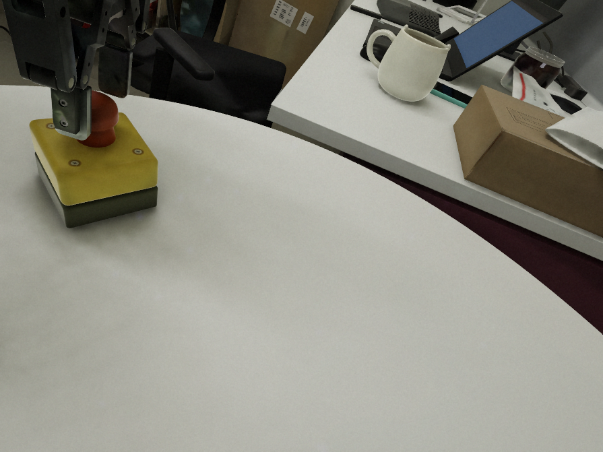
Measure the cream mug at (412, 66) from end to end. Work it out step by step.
Actual size ≈ 14.8 cm
Opposite edges: (367, 45), (438, 78)
Size in the image = √((438 - 367)² + (78 - 45)²) = 78 px
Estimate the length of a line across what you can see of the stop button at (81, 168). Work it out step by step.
Actual size ≈ 8.2 cm
Opposite edges: (45, 187), (142, 138)
Size in the image = √((142 - 45)² + (187 - 138)²) = 109 px
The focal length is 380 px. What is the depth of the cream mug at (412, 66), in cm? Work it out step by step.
Distance = focal length × actual size / size in the image = 380 × 14.8 / 78 = 72.1 cm
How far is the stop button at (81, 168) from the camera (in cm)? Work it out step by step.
Distance = focal length × actual size / size in the image = 380 × 8.2 / 109 = 28.6 cm
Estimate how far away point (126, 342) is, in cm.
23.4
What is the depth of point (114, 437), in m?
0.20
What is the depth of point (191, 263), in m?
0.29
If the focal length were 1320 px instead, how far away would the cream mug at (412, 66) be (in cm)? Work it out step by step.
Distance = focal length × actual size / size in the image = 1320 × 14.8 / 78 = 250.5 cm
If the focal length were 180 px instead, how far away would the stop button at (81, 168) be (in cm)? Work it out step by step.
Distance = focal length × actual size / size in the image = 180 × 8.2 / 109 = 13.5 cm
